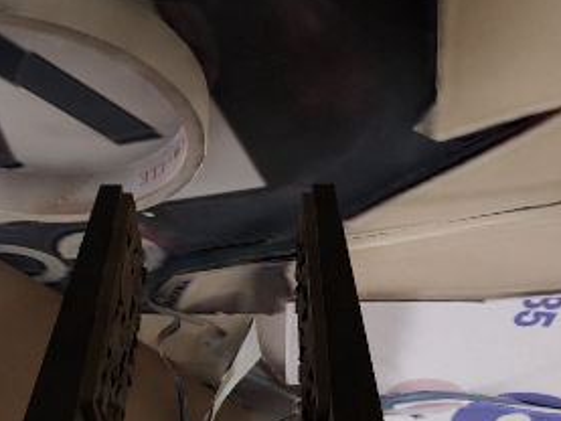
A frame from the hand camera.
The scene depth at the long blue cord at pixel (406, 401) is 32 cm.
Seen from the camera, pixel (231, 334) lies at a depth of 32 cm.
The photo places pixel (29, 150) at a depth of 19 cm.
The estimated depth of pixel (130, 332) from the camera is 13 cm.
